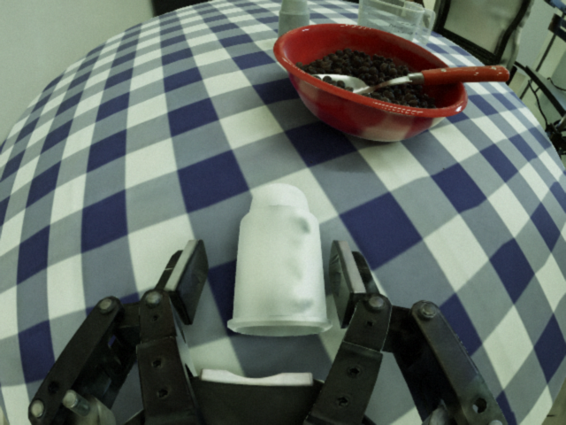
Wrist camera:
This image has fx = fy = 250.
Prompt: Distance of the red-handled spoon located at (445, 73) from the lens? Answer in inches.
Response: The estimated depth of the red-handled spoon located at (445, 73) from the camera is 6.2 inches.

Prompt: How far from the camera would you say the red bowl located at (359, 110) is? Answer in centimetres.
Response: The distance between the lens and the red bowl located at (359, 110) is 14.1 centimetres.

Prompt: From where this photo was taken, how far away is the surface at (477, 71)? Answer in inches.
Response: The z-distance from the camera to the surface at (477, 71) is 5.6 inches.

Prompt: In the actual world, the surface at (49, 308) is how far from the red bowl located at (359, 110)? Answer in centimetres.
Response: In the real scene, the surface at (49, 308) and the red bowl located at (359, 110) are separated by 24.8 centimetres, point to point.

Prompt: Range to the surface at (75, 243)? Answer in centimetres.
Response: From the viewpoint of this photo, the surface at (75, 243) is 14.1 centimetres away.

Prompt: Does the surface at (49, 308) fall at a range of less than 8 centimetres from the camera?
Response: no

